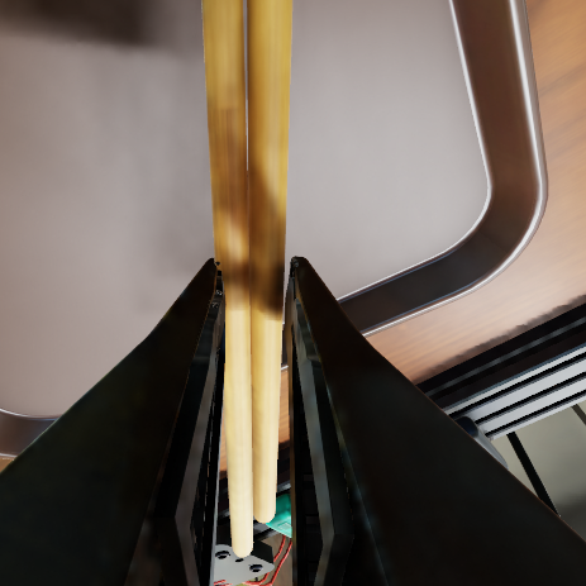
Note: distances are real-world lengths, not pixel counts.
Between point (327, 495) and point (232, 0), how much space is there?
0.199ft

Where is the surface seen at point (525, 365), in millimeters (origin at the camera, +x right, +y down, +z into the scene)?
(127, 29, 276)

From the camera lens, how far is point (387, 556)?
0.127 ft

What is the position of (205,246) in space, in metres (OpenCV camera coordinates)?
(-0.040, -0.024, 0.180)

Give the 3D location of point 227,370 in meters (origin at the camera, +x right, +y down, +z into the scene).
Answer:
(-0.018, 0.015, 0.112)

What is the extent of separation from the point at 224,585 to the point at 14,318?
27.0cm

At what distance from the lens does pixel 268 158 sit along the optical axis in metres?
0.070

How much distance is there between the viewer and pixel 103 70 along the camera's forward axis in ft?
0.380

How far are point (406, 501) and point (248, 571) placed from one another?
36.3 centimetres

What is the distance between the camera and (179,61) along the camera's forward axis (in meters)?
0.119

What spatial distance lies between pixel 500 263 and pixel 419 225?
1.52 inches

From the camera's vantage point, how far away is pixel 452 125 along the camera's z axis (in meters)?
0.160

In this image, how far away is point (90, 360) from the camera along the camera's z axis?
22.0 cm

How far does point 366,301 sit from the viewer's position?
0.220 meters

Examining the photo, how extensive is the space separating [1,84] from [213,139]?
0.333ft

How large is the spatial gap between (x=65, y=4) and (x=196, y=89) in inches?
1.89

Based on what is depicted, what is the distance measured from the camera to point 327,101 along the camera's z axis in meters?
0.141

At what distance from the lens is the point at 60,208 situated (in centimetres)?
15.2
